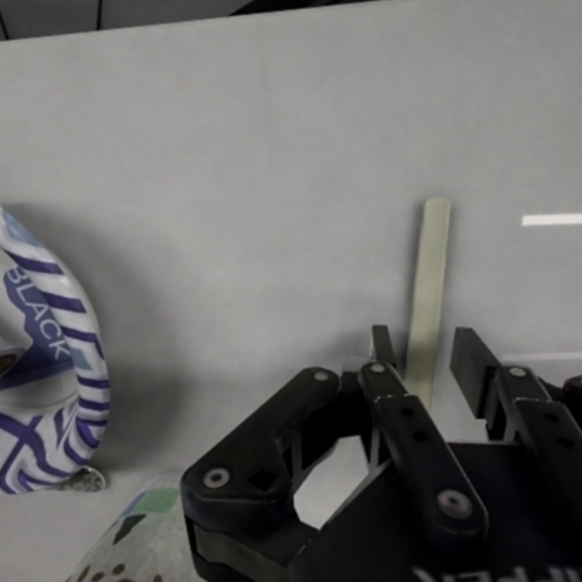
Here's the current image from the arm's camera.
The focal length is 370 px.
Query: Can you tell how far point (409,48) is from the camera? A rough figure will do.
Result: Roughly 14cm from the viewpoint.
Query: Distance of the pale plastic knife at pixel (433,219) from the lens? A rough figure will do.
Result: Its depth is about 15cm.
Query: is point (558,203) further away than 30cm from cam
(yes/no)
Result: No
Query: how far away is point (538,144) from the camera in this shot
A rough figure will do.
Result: 14cm or so.
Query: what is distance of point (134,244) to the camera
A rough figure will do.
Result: Looks like 18cm.
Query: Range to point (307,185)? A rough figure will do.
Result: Somewhere near 16cm.
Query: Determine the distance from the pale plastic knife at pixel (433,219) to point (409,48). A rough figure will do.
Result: About 6cm, straight-line.
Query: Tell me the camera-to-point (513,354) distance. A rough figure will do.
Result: It's about 17cm away.
